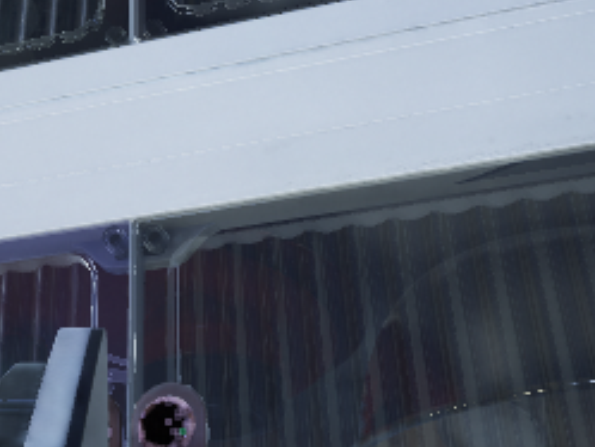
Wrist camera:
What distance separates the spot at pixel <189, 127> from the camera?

12.4 in

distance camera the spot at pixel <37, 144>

12.8 in

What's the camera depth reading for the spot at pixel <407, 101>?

11.9 in

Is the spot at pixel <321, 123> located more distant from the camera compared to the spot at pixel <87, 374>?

yes

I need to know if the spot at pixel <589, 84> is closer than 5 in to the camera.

no

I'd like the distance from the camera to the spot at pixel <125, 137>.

12.5 in

